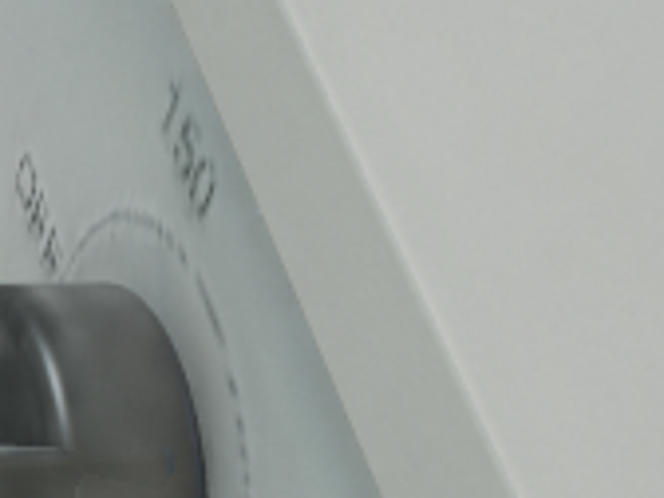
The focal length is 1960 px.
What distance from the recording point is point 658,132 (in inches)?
5.07

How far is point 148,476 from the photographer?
0.519ft

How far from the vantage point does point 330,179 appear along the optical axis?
120 mm

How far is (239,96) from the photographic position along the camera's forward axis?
0.131m

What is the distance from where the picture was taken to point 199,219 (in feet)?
0.536

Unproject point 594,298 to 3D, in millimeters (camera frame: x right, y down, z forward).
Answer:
(15, 3, 115)

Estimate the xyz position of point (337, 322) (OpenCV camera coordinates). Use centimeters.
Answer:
(0.0, 0.4, 11.9)

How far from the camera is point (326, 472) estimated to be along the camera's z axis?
0.144 metres

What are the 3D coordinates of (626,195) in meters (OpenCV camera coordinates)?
(0.018, -0.003, 0.123)

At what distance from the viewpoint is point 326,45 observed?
0.123m

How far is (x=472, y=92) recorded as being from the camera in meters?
0.125

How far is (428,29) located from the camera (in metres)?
0.128
